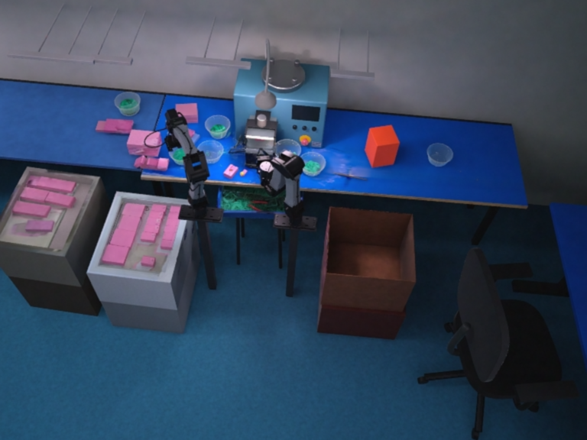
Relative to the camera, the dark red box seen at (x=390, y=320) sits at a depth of two hundred ninety-eight centimetres.
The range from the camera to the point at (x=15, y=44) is three hundred three centimetres.
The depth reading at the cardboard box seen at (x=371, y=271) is three hundred six centimetres.
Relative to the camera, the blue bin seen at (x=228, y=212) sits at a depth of two hundred eighty-one centimetres.
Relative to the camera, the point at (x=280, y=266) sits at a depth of three hundred thirty-nine centimetres.
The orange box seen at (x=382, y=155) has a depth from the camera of two hundred eighty-seven centimetres.
